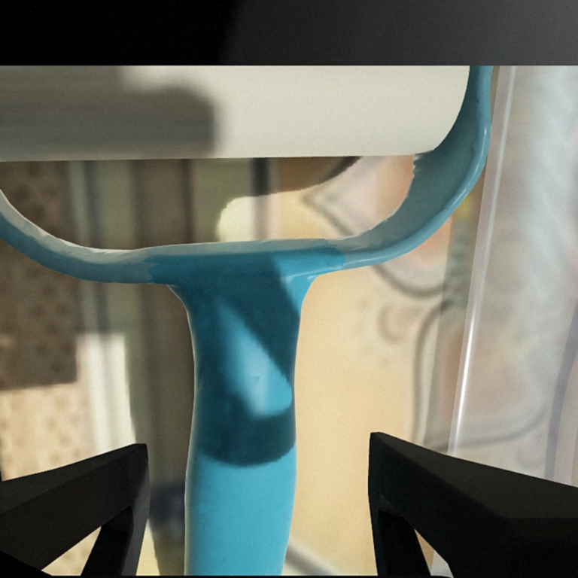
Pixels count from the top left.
Between pixel 72,464 and pixel 448,163, what's closest to the camera? Return JSON.

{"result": "pixel 72,464"}

which one is more distant pixel 409,137 or pixel 485,473
Return JSON.

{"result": "pixel 409,137"}

Calculate the distance from pixel 409,137 to pixel 72,464. (in cm) Return JSON.

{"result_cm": 9.3}

i need the depth for pixel 190,117
(in cm) Return JSON.

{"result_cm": 12.2}

Find the distance between pixel 117,574 and the camera. (in cm) Return JSON.

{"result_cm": 11.7}

please estimate depth for pixel 389,135
(in cm) Return JSON.

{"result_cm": 13.8}

